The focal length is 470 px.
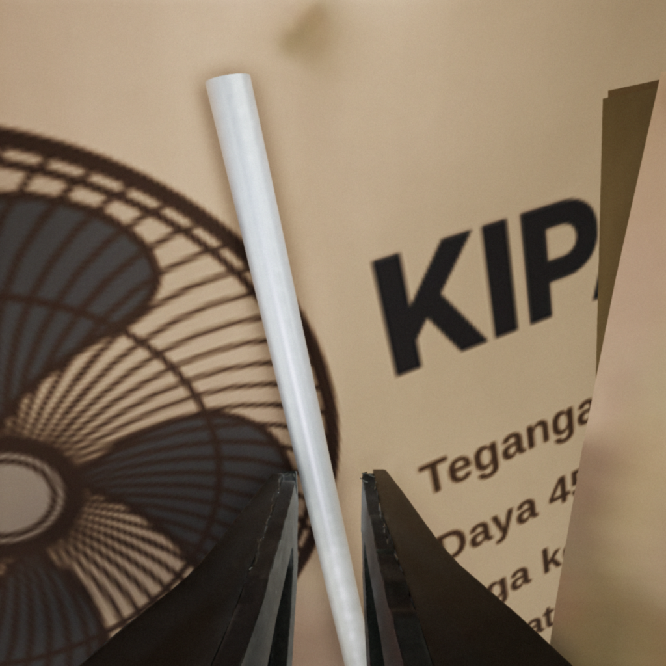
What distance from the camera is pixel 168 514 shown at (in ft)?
0.32

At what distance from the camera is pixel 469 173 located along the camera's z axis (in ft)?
0.33

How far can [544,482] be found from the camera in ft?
0.44

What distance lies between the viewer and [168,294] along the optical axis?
8.6cm

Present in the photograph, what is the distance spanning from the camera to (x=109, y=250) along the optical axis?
0.267ft

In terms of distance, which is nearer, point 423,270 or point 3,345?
point 3,345

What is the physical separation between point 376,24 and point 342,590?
118 mm

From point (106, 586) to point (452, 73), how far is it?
12.5 centimetres

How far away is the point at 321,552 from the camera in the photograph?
0.11 metres

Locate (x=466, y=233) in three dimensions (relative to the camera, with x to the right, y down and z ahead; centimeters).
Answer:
(2.9, -2.2, 10.3)

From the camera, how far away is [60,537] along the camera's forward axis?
0.303 feet

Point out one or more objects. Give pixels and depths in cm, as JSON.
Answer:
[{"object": "light grey rod", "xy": [242, 151], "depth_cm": 7.7}]

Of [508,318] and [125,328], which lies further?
[508,318]

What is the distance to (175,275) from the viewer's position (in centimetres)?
8.6

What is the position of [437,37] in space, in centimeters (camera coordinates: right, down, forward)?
(2.0, -5.6, 8.9)

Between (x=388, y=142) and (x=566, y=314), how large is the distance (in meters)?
0.06

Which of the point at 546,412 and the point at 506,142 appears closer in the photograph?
the point at 506,142

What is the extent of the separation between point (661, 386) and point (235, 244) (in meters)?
0.07
